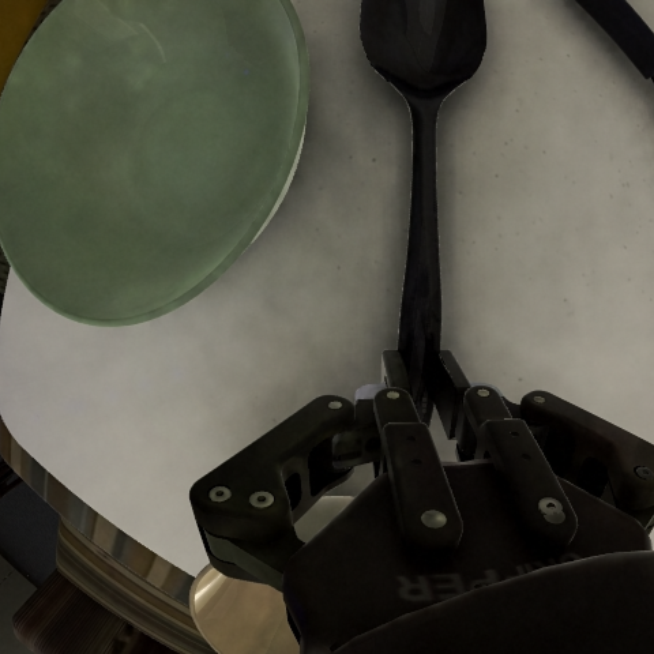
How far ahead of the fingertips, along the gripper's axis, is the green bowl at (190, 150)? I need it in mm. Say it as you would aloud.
forty-three millimetres
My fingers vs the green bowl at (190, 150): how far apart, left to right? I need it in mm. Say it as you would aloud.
left: one hundred eight millimetres
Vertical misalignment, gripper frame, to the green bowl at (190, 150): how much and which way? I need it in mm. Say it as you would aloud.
up: ninety-eight millimetres
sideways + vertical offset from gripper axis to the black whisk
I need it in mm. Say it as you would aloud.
right: one hundred six millimetres / up: one hundred seventy millimetres
